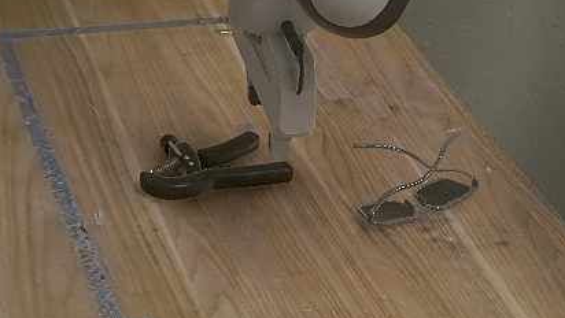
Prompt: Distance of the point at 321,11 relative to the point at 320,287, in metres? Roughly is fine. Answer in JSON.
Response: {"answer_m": 0.3}

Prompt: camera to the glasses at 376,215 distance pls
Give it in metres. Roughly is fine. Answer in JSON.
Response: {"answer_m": 1.5}

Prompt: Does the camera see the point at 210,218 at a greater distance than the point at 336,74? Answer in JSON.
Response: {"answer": false}

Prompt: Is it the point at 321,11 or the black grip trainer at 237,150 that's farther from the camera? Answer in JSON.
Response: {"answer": "black grip trainer at 237,150"}

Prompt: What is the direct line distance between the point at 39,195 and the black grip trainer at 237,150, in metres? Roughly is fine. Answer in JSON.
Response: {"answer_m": 0.2}

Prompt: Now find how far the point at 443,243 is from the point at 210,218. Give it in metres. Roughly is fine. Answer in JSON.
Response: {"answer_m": 0.2}

